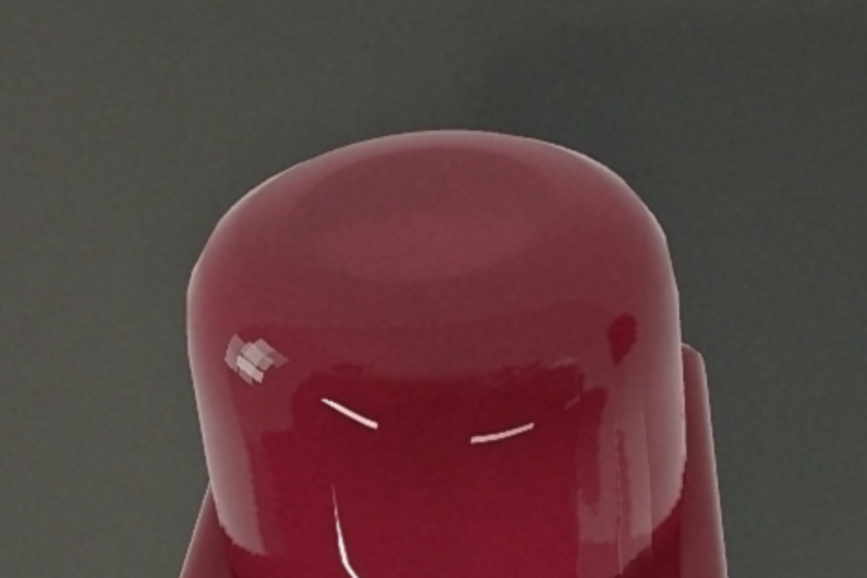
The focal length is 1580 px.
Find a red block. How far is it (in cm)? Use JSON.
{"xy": [542, 556], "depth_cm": 8.1}
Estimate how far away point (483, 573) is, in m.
0.08
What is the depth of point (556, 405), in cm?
7.7
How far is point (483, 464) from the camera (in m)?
0.08
